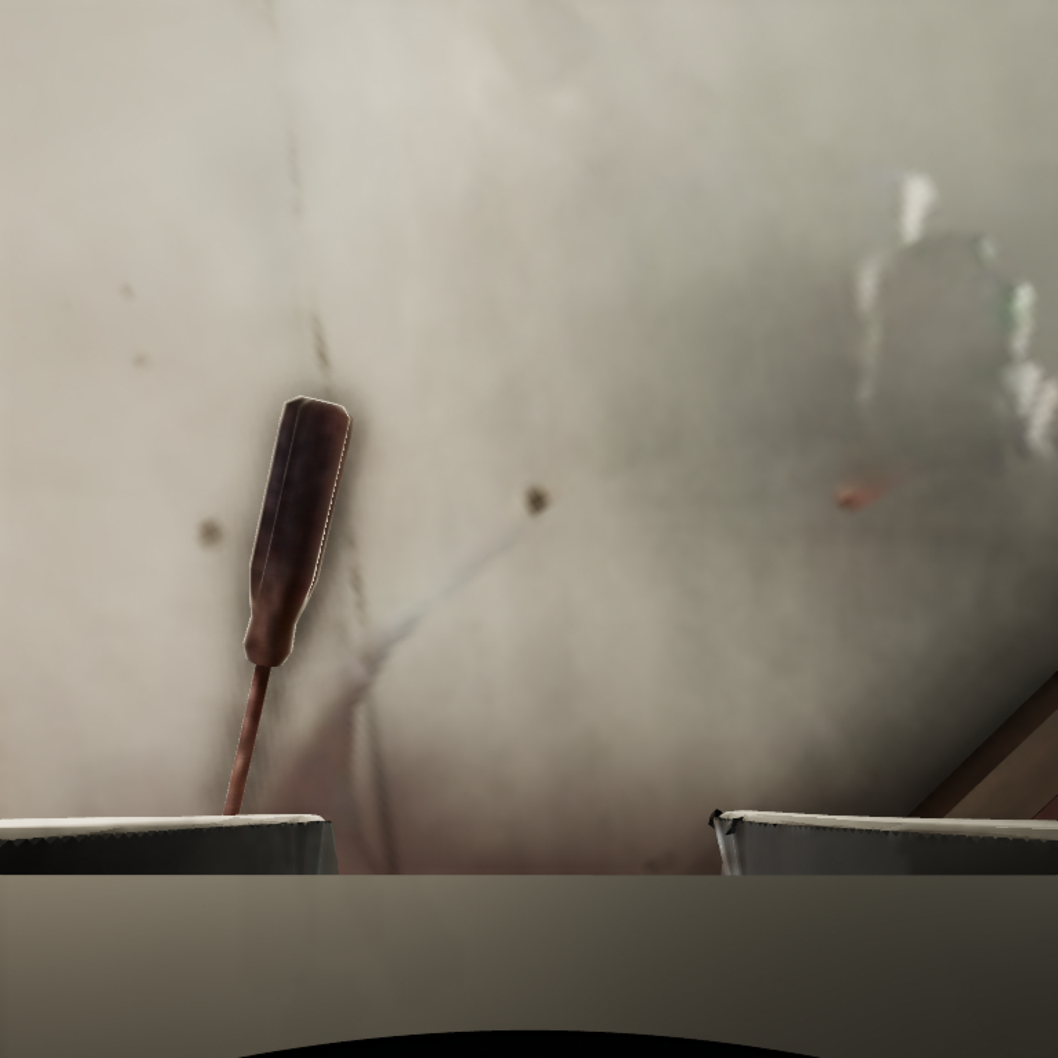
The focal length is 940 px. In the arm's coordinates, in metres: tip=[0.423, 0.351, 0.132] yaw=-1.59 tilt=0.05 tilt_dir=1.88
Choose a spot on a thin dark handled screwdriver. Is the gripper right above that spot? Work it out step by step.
Thin dark handled screwdriver: pixel (302, 420)
Going straight down, the gripper lands at: (550, 656)
Gap right in the picture ≈ -0.047 m
Gap up in the picture ≈ 0.050 m
Picture right, in the arm's axes = (cos(yaw), sin(yaw)) = (cos(-1.59), sin(-1.59)) = (-0.019, -1.000)
Picture up, in the arm's axes = (-sin(yaw), cos(yaw)) = (1.000, -0.019)
Move = gap right · picture right + gap up · picture up = -0.047 · (-0.019, -1.000) + 0.050 · (1.000, -0.019) = (0.051, 0.046) m
New position = tip + move = (0.423, 0.351) + (0.051, 0.046) = (0.474, 0.397) m
Distance to move = √(0.051² + 0.046²) = 0.069 m
Lined up (within 0.02 m)? 0.069 ≥ 0.02, so no
